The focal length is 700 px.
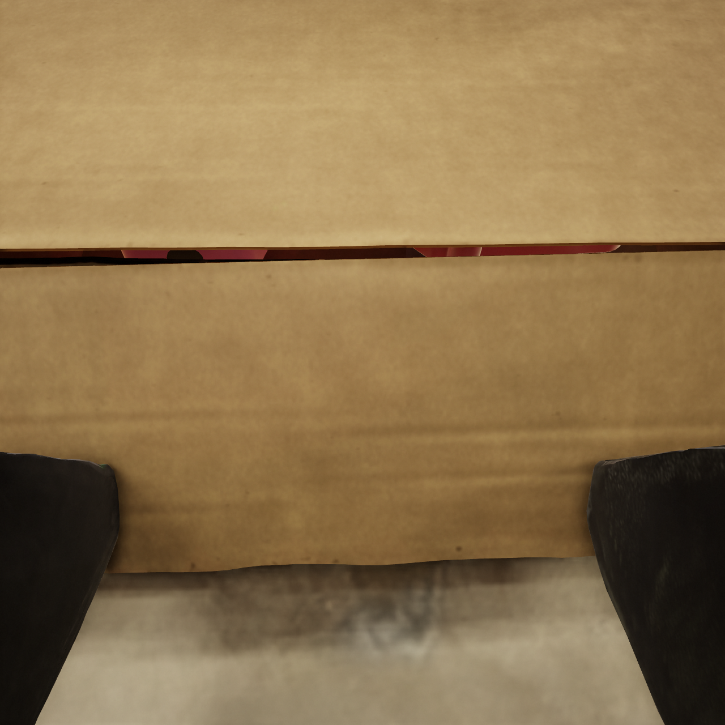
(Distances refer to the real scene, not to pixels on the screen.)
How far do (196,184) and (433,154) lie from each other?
39 millimetres

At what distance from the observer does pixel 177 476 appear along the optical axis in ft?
0.367

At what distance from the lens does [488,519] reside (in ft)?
0.377

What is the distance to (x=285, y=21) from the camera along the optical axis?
0.141m

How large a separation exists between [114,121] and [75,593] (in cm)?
7.8

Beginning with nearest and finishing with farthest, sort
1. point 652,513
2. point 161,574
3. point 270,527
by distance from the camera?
point 652,513 < point 270,527 < point 161,574

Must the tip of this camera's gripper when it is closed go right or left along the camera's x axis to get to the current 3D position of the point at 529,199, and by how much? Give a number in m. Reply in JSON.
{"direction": "right", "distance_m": 0.028}

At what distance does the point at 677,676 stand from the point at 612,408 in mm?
41

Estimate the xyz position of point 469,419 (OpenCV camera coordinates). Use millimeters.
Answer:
(17, 9, 111)

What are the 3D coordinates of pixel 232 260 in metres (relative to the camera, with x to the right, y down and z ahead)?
(-0.021, -0.016, 0.113)

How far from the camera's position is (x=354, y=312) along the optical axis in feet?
0.348

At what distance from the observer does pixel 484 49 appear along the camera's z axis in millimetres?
134

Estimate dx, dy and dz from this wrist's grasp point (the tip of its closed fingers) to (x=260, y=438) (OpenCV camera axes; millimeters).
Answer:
(-15, -1, 2)

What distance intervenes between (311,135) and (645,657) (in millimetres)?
94

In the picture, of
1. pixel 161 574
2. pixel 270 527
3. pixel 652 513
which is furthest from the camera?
pixel 161 574

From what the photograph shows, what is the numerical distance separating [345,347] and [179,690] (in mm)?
70

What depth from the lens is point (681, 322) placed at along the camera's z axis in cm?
10.7

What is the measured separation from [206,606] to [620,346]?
8.9 cm

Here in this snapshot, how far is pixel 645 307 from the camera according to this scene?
10.7 cm

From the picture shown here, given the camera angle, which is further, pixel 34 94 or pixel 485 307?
pixel 34 94

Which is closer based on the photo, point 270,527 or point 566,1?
point 270,527

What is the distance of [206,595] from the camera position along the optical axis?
0.134 meters

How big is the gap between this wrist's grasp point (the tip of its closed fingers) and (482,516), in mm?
25

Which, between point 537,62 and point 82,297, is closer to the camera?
point 82,297

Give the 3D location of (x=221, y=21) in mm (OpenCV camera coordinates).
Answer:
(-28, -68, 141)

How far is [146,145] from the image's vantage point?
11.8 centimetres

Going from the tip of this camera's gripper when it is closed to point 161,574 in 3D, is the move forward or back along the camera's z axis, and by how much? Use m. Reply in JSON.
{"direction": "forward", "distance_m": 0.028}
